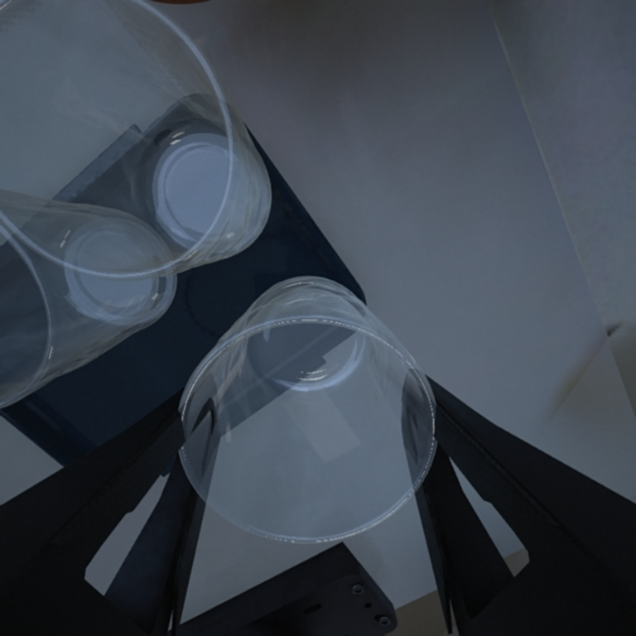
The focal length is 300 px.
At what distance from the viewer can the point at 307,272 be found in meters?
0.175

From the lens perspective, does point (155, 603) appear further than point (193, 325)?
No

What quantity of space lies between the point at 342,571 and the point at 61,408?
21.9 centimetres

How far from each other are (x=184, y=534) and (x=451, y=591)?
0.070 metres

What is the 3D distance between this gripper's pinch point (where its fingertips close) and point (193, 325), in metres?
0.109

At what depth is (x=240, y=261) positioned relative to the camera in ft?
0.564

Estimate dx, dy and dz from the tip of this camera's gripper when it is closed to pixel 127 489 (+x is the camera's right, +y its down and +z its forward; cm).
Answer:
(-3.1, 0.7, -4.8)

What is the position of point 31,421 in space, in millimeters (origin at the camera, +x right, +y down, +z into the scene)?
(-178, 64, 186)

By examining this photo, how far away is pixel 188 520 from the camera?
78 millimetres

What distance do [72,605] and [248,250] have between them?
15.0cm

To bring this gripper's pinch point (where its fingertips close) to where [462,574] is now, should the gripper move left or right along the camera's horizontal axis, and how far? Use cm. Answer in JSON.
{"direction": "right", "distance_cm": 3.8}

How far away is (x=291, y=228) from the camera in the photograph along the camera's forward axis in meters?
0.169

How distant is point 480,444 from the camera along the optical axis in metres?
0.060

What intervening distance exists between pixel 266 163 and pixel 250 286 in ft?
0.215

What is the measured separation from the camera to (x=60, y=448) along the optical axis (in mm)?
190

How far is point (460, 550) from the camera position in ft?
0.245

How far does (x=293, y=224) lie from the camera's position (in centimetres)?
16.8

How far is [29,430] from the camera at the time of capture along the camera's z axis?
183 millimetres

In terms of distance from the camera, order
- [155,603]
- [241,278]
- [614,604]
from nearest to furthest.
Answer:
[614,604] → [155,603] → [241,278]

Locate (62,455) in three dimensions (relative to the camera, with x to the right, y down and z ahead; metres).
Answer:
(-0.162, 0.087, 0.189)

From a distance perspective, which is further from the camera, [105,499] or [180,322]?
[180,322]

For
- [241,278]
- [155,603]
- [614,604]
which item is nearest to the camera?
[614,604]

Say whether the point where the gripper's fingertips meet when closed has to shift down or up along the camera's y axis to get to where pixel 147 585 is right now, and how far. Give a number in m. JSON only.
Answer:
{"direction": "down", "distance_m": 0.039}

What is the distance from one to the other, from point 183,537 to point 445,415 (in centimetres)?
7.5

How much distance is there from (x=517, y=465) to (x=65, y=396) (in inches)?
9.42

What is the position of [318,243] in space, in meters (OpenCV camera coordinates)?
(0.000, -0.041, 0.167)

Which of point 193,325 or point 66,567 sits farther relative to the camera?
point 193,325
